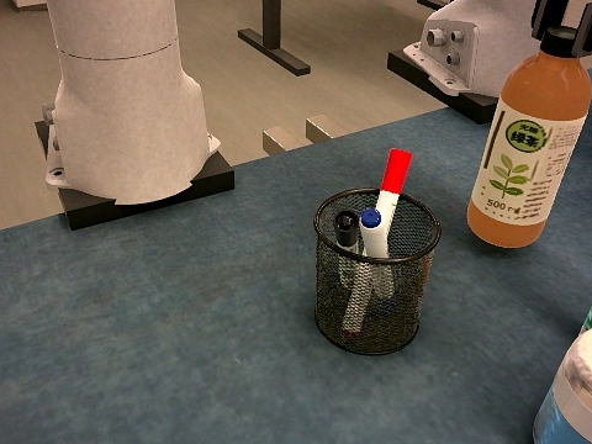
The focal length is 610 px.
What depth would a depth sensor at the camera report for the amber drink bottle seen at column 526, row 135?
[A] 29 cm [B] 77 cm [C] 125 cm [D] 47 cm
-> D
How long is the amber drink bottle seen at column 526, row 135 please?
[A] 16 cm [B] 31 cm
-> A
Next, the distance between the white marker seen at column 370, row 222 and the amber drink bottle seen at column 526, row 135.
[A] 18 cm [B] 38 cm
-> A
Is the black mesh pen cup seen at column 385, row 342 nearer to the camera than the white marker seen at column 370, row 222, or the other way round?
[A] the black mesh pen cup [B] the white marker
-> B
